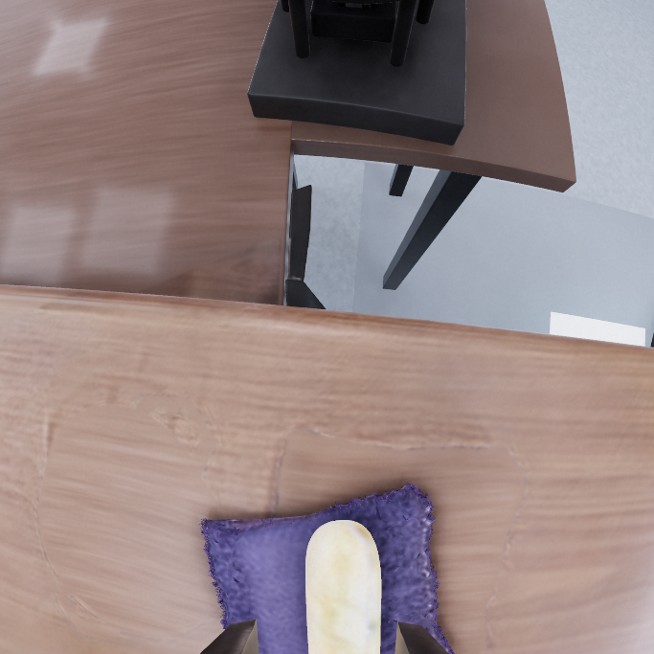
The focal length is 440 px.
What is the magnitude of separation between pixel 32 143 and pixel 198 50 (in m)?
0.134

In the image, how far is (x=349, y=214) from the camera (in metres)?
0.966

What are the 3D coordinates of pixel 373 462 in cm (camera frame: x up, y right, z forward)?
(-6.4, 2.2, 19.9)

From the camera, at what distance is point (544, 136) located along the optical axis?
9.41 inches

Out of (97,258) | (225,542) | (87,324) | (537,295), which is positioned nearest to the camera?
(225,542)

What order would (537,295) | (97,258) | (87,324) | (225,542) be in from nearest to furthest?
(225,542) → (87,324) → (97,258) → (537,295)

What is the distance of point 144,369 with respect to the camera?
0.205m

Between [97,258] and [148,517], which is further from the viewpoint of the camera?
[97,258]

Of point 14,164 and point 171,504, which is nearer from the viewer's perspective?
point 171,504

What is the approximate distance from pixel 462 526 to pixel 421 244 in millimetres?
467

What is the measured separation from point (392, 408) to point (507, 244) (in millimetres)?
879

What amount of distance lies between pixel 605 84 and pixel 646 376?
1297 mm

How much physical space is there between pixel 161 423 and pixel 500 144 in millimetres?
248

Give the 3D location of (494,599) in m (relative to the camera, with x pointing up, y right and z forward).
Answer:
(-0.144, 0.090, 0.190)

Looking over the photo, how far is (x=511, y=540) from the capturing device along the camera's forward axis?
7.63 inches

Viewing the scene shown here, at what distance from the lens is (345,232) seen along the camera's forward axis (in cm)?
96.2

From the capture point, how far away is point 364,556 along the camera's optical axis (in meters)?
0.164

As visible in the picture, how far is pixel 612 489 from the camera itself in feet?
0.641

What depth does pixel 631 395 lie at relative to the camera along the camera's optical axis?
201 mm

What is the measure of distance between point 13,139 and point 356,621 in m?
0.367

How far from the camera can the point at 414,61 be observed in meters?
0.217

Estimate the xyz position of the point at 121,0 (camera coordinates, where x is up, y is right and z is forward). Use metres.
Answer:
(0.262, -0.162, 0.256)

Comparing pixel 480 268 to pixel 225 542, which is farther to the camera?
pixel 480 268
